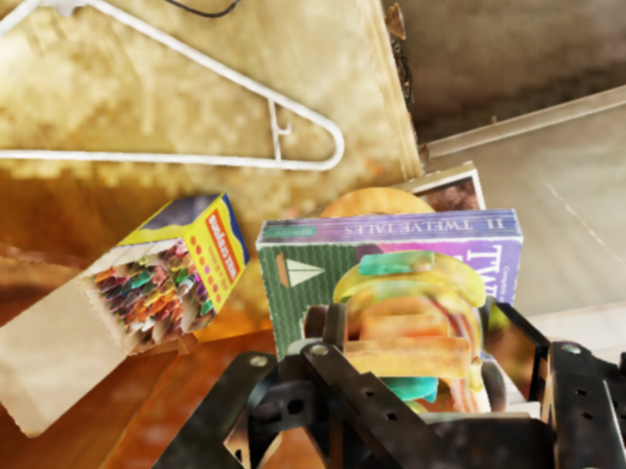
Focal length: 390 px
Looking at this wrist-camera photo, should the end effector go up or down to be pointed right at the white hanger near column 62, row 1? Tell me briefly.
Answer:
In the picture, up.
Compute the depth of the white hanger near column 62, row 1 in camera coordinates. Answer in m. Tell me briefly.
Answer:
About 0.284 m.
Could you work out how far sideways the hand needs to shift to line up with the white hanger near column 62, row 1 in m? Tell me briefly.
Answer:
Estimate: 0.234 m to the left.
